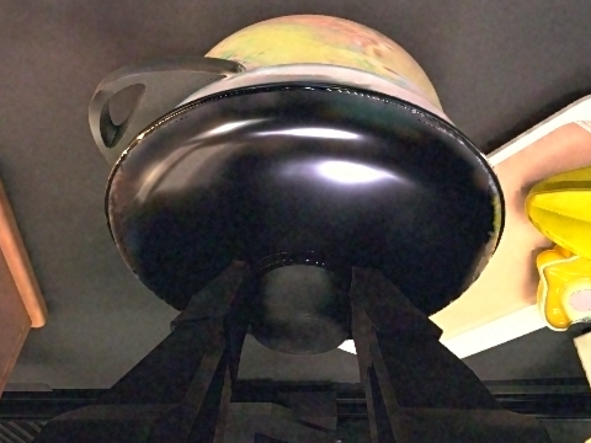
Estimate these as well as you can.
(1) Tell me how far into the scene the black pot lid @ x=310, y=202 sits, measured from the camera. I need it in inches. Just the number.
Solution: 4.7
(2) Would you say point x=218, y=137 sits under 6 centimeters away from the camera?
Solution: no
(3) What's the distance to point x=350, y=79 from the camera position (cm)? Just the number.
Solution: 13.0
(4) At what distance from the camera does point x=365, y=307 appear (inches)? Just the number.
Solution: 4.7
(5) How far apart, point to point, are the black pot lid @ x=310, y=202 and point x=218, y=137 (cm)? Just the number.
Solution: 2.7
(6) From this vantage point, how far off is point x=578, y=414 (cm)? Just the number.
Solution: 41.8
